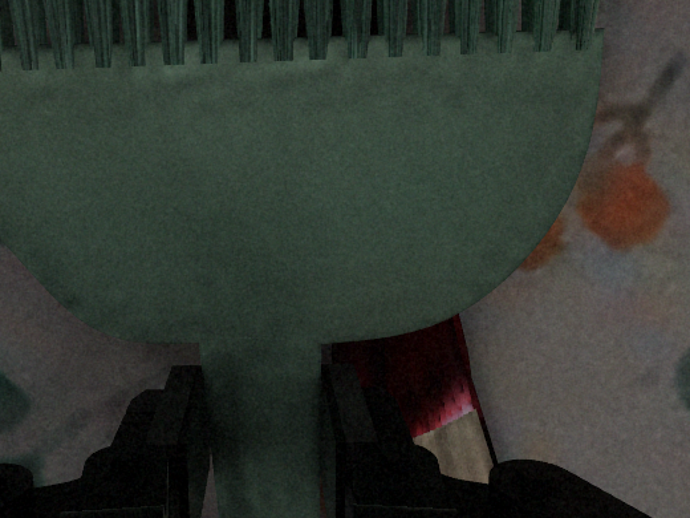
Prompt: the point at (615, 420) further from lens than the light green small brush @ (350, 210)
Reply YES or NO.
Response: YES

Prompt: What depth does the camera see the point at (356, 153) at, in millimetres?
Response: I'd say 138 millimetres.

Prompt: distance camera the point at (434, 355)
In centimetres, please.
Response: The depth is 19.7 centimetres.

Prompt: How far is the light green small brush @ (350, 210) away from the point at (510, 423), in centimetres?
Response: Estimated: 10.1 centimetres.

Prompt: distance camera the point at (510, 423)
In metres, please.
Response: About 0.215 metres from the camera.

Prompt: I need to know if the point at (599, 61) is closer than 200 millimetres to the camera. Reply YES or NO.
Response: YES

